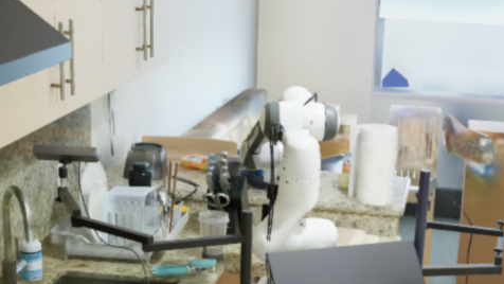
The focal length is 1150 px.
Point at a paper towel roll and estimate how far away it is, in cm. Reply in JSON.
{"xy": [370, 170], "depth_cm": 418.3}
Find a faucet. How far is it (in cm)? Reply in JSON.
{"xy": [9, 280], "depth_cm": 344.4}
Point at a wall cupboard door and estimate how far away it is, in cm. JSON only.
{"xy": [123, 1], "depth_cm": 355.0}
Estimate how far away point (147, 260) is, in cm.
378.6
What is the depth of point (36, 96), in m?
2.891
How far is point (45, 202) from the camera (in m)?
3.863
